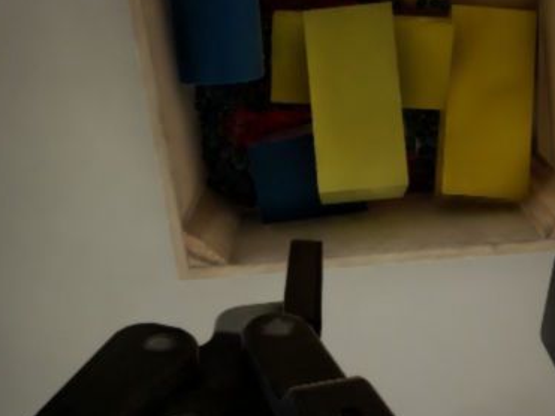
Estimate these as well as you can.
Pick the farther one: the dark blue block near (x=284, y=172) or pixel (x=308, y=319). the dark blue block near (x=284, y=172)
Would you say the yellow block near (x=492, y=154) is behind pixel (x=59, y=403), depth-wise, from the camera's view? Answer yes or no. yes
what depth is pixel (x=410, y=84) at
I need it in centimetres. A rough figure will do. 26 cm
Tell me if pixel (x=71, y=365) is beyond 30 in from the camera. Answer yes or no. no
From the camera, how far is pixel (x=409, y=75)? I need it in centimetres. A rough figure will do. 26 cm
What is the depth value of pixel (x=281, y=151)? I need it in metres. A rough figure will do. 0.26 m
